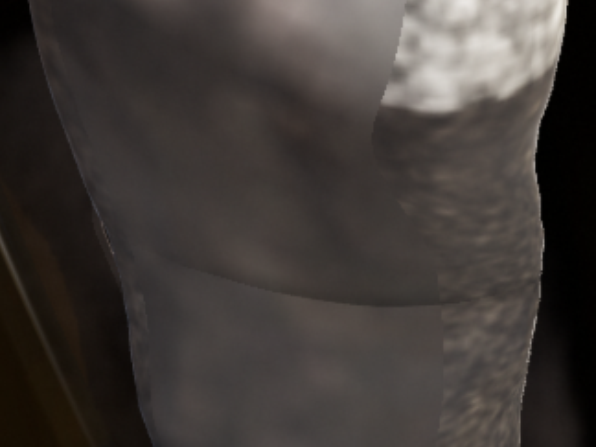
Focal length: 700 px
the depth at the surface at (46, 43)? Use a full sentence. The distance between the lens and the surface at (46, 43) is 96 millimetres.
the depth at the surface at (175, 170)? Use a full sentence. The distance between the lens and the surface at (175, 170) is 104 millimetres.
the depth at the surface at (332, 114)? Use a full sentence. The distance between the lens and the surface at (332, 114) is 82 millimetres.
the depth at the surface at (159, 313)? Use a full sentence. The distance between the lens and the surface at (159, 313) is 121 millimetres.
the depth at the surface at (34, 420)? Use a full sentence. The distance between the lens and the surface at (34, 420) is 152 millimetres.
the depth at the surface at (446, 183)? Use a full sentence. The distance between the lens and the surface at (446, 183) is 90 millimetres.
